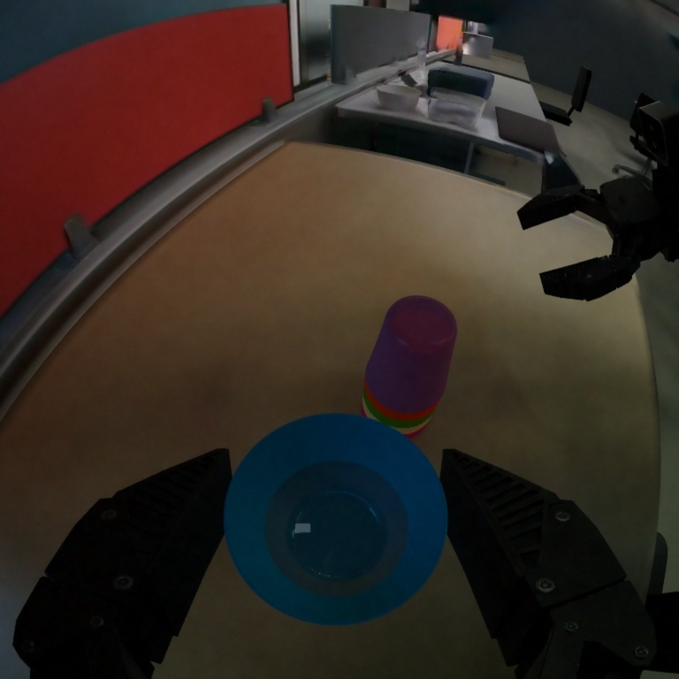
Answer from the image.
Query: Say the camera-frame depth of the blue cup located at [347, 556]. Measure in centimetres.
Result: It's 13.2 cm away.
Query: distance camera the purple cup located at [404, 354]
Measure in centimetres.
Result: 25.3 cm.
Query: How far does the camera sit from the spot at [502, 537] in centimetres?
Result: The spot at [502, 537] sits about 6.9 cm away.
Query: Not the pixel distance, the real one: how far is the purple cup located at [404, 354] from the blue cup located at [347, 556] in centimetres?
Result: Roughly 15.3 cm.
